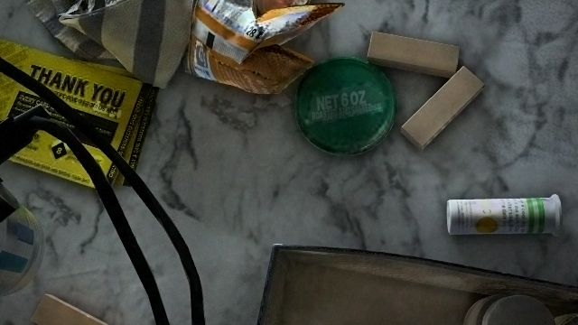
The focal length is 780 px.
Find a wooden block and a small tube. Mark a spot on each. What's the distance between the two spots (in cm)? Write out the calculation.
Wooden block: pixel (388, 48), depth ~ 66.9 cm
Small tube: pixel (522, 218), depth ~ 61.5 cm
Offset in the image plane ~ 17.2 cm
Depth offset = 66.9 - 61.5 = 5.4 cm
Distance = sqrt(offset in the image plane**2 + depth offset**2) = sqrt(17.2**2 + 5.4**2) = 18.0 cm
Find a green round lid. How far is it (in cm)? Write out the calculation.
Position in the image: (333, 97)
Edge pixels: (294, 106), (396, 106)
Span in pixels = 396 - 294 = 102 px
Actual span ~ 8.7 cm
Depth = focal length * actual span / span in pixels = 780 * 8.7 / 102 = 66.5 cm
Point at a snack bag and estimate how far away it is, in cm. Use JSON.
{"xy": [220, 38], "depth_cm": 62.3}
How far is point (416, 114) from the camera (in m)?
0.66
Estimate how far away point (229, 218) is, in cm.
66.2
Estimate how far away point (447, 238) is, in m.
0.65
